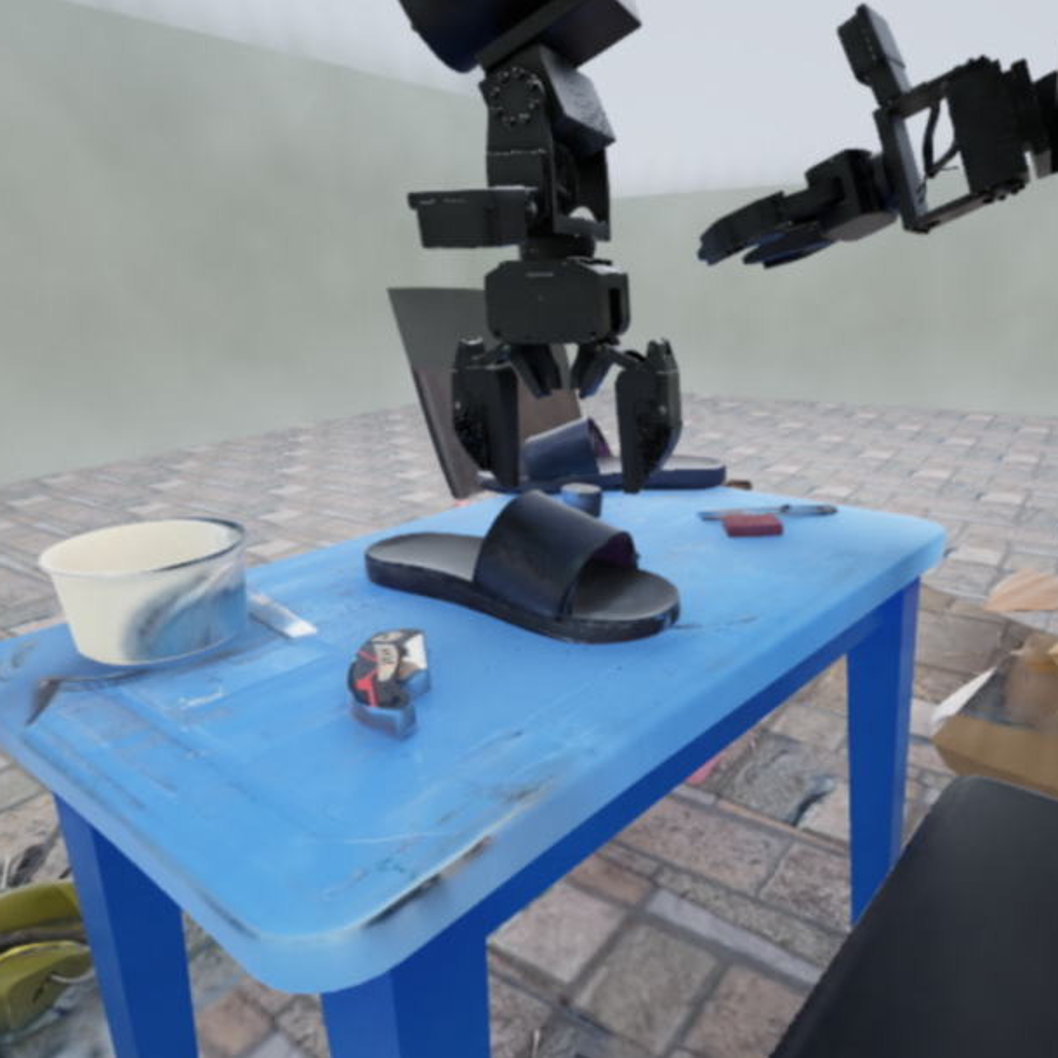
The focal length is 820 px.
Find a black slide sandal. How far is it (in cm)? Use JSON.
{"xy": [534, 574], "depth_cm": 54.7}
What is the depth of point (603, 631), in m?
0.529
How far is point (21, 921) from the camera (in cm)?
96.5
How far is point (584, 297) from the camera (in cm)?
50.3
